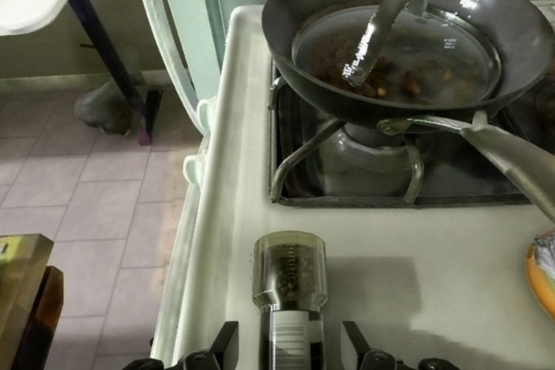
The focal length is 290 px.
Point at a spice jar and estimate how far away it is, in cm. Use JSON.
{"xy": [281, 368], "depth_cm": 13.7}
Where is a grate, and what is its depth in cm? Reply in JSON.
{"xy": [418, 173], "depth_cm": 20.1}
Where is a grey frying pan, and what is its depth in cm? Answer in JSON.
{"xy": [483, 1], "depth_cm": 25.0}
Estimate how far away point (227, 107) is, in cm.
27.2
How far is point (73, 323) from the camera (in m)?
1.04
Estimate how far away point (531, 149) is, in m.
0.12
